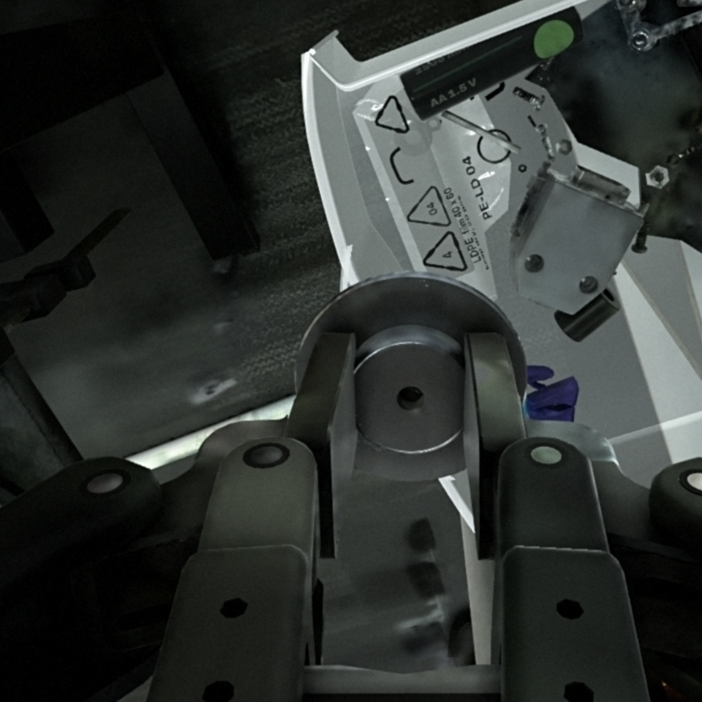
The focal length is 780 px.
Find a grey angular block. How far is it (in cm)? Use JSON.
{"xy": [574, 261], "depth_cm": 22.2}
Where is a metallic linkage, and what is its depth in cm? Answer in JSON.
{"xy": [633, 2], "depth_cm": 20.1}
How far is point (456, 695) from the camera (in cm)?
6.9
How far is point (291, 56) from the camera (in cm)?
109.6
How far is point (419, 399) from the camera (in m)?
0.144
